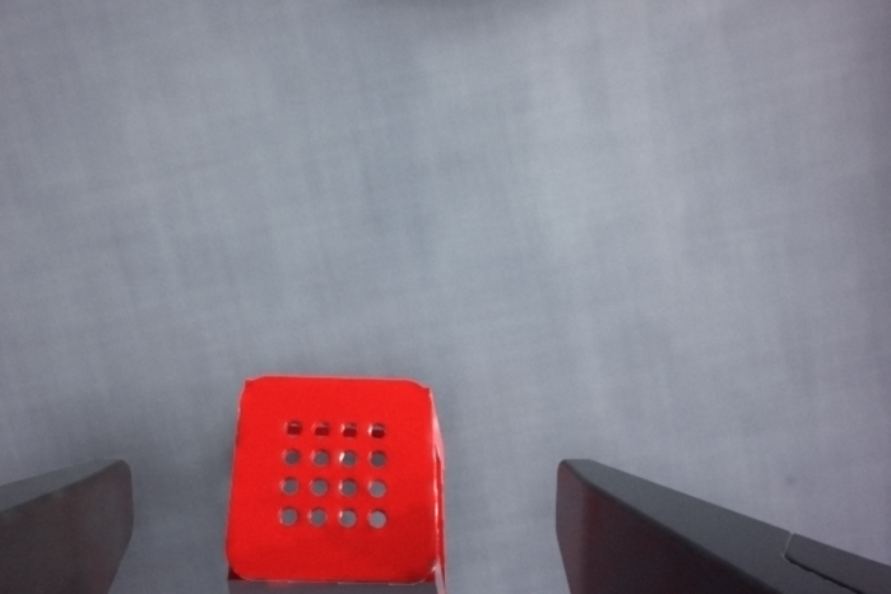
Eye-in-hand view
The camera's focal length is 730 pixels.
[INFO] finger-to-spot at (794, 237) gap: 9 cm
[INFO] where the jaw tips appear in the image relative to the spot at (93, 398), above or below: Below
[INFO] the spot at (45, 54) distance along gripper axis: 4 cm
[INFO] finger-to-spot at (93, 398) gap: 6 cm
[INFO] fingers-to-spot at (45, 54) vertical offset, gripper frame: Up: 6 cm
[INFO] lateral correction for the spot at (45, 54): Left
